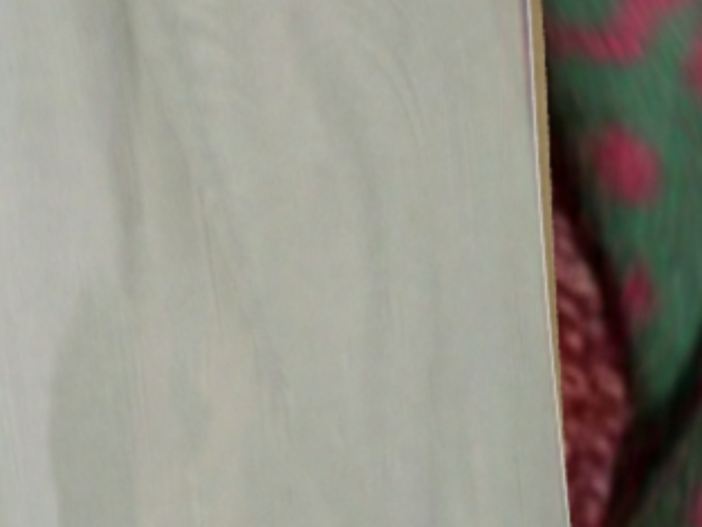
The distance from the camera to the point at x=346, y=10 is 34 centimeters.
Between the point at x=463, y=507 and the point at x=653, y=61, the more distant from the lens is the point at x=653, y=61.
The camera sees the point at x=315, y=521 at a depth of 30 centimeters.
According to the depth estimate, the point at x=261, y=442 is 29 centimeters from the camera.
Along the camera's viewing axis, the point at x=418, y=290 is 36 centimeters out.
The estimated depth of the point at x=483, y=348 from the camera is 38 centimeters.
